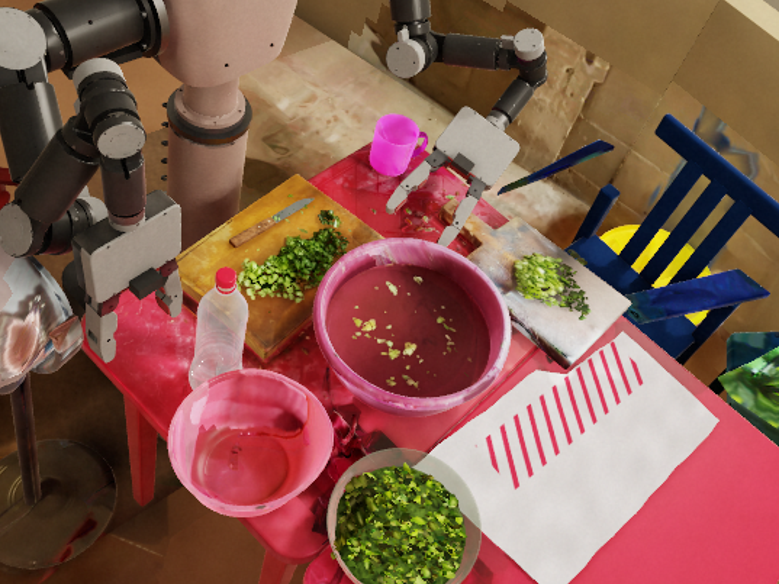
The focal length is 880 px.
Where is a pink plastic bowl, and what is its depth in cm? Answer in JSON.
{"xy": [251, 462], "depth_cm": 143.5}
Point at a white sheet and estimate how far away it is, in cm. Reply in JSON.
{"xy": [582, 474], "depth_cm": 157.2}
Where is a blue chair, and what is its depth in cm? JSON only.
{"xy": [669, 302], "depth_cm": 209.1}
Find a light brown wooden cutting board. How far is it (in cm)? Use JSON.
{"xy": [215, 254], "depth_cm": 164.0}
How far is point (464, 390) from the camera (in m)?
1.492
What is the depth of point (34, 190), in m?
1.113
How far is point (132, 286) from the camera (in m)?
1.233
